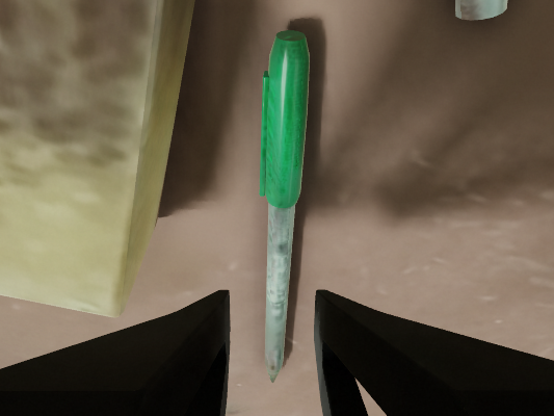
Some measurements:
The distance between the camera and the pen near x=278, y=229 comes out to 13.2 cm.
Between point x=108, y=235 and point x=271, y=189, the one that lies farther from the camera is point x=271, y=189.
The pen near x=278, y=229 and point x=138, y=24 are 7.6 cm apart.
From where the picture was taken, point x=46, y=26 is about 6.7 cm away.
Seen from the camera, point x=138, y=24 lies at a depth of 6.6 cm.
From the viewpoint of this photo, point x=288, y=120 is 10.7 cm away.
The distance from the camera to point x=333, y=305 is 9.2 cm.
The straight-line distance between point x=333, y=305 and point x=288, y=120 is 4.4 cm.
